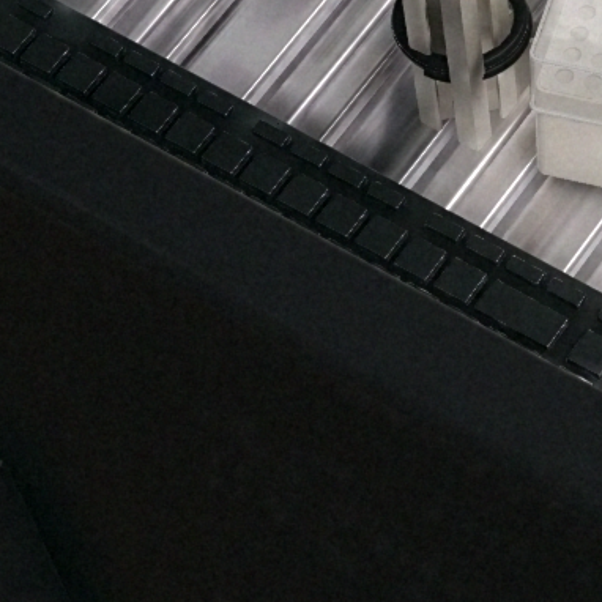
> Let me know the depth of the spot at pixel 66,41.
116.3 cm
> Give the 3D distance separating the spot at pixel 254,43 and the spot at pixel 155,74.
5.2 cm
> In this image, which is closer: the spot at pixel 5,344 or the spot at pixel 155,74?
The spot at pixel 5,344
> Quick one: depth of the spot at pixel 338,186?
111.0 cm
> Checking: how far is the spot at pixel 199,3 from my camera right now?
118.8 cm
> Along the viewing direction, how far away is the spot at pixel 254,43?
117.4 cm
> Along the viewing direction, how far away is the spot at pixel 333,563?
68.4 cm
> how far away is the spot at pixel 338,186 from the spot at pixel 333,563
44.0 cm
